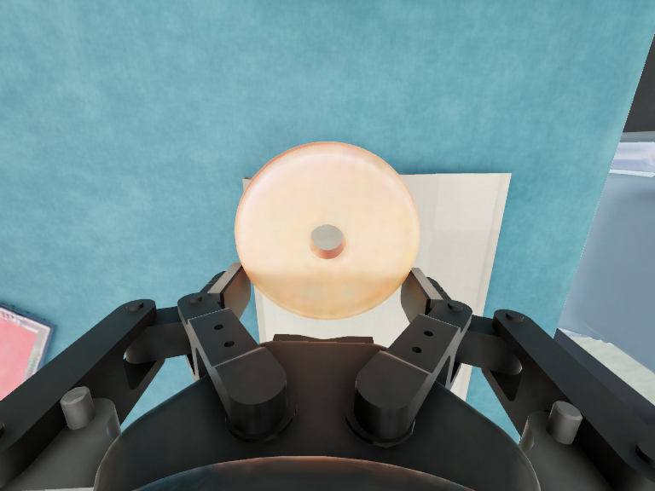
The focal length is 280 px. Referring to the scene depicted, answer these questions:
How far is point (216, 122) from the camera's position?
0.734ft

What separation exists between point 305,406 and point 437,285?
0.09m

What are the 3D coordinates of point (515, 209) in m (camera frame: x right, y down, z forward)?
(0.164, -0.032, 0.244)

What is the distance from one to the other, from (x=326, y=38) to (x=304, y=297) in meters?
0.19

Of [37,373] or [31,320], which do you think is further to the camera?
[31,320]

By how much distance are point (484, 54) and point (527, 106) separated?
0.172 ft

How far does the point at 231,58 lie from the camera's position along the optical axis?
20.9 cm

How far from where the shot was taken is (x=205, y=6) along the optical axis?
199 mm

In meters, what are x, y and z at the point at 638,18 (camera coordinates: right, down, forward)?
(0.220, -0.161, 0.198)

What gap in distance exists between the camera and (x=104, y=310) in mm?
284

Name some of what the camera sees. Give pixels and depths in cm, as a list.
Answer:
- orange ring toy (364,208): 12.5 cm

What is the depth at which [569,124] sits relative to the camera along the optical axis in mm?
221

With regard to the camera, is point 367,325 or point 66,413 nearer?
point 66,413

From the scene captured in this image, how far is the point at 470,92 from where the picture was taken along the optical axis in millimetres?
215

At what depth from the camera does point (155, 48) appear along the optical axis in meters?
0.21

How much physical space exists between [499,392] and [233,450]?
86mm

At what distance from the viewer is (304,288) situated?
0.453 feet

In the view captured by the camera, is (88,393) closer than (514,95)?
Yes
